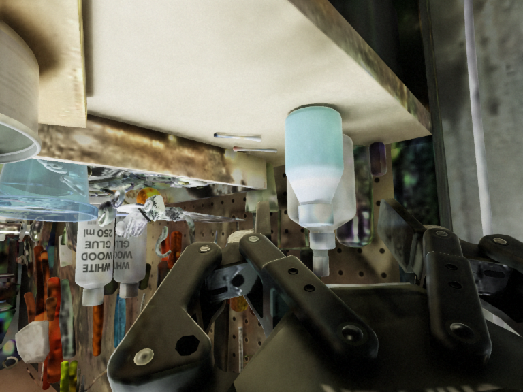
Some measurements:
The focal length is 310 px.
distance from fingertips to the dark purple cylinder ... 0.139 m
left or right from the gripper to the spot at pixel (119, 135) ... Left
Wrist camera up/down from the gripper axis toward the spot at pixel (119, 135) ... Up
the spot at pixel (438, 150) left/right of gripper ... Right
